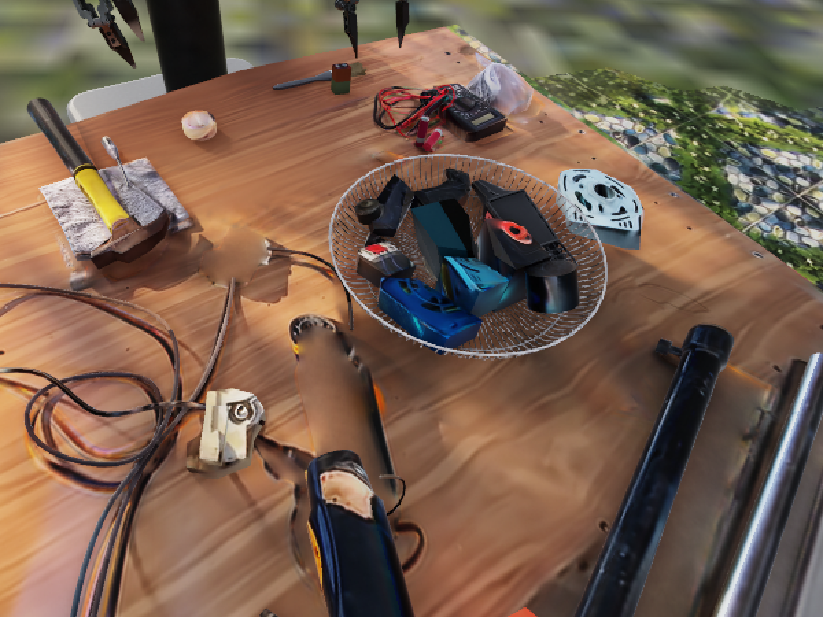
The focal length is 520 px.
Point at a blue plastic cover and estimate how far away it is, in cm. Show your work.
Pixel: (421, 321)
Edges: (379, 284), (467, 341)
Span in pixels = sqrt((467 - 379)**2 + (341 - 284)**2) = 105 px
Actual span ~ 12.3 cm
Distance from the camera = focal length * actual span / span in pixels = 520 * 12.3 / 105 = 60.9 cm
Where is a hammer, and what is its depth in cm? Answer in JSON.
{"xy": [130, 244], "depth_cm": 63.5}
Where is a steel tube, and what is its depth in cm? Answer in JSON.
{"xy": [766, 540], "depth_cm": 49.5}
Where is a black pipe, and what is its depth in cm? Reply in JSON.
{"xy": [652, 498], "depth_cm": 49.3}
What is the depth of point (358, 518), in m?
0.433
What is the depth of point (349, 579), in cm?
41.0
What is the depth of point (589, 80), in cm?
193.6
